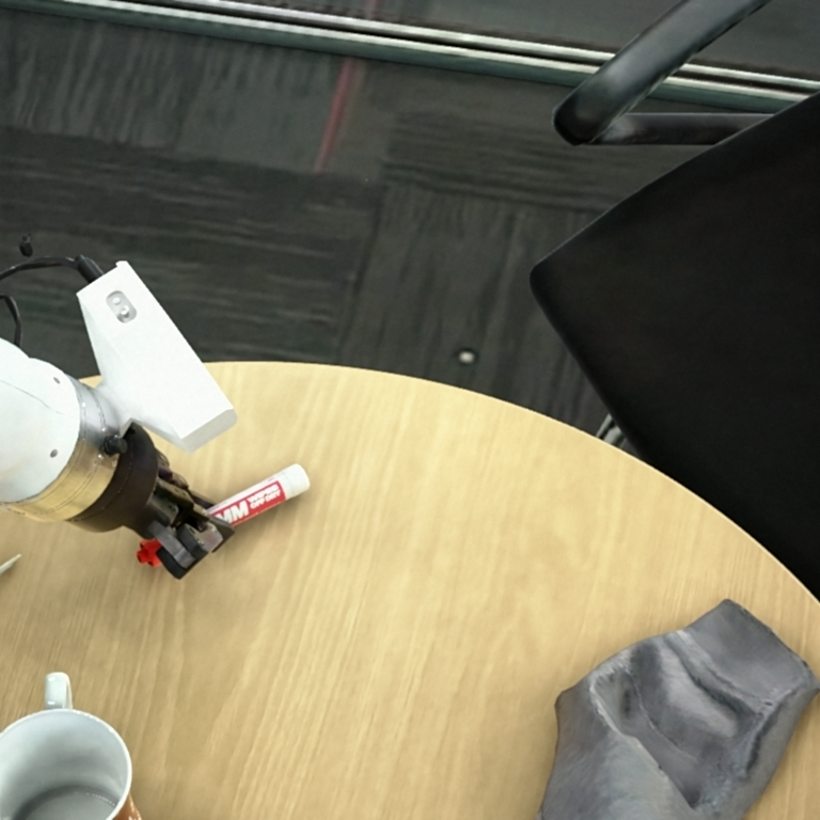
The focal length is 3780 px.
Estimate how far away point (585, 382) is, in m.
3.403
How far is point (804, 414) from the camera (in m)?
2.753
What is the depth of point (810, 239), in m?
2.843
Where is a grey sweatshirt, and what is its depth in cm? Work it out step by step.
Pixel: (725, 697)
Endpoints: (555, 709), (805, 709)
Span in pixels = 805 - 555 = 250 px
Real span ≈ 15.4 cm
Depth = focal length × real span / span in pixels = 3780 × 15.4 / 250 = 232.8 cm
